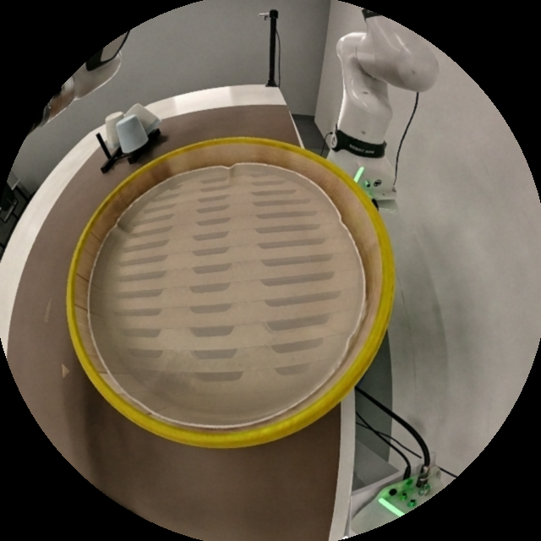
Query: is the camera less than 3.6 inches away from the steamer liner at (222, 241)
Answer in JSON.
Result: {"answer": false}
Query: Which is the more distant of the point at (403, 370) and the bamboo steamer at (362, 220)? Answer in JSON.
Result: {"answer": "point at (403, 370)"}
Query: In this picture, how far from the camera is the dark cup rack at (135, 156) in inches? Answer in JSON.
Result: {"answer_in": 13.3}
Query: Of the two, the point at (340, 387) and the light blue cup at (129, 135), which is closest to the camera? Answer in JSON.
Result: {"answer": "point at (340, 387)"}
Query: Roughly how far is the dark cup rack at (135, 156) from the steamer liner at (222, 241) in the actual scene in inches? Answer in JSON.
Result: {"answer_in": 17.7}
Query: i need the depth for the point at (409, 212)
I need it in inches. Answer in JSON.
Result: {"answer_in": 28.1}
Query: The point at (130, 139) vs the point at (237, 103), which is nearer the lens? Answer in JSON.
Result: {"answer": "point at (130, 139)"}
